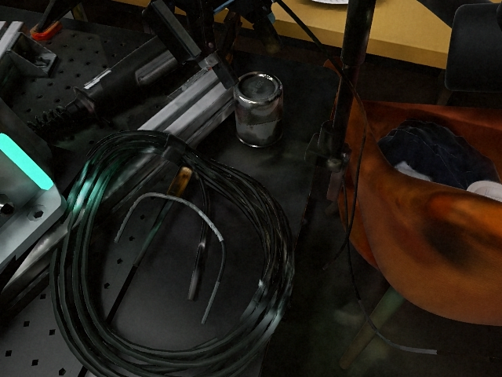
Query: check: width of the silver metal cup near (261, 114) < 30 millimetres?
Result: no
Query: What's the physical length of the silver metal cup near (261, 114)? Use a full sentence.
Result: The object referred to as the silver metal cup near (261, 114) is roughly 86 millimetres long.
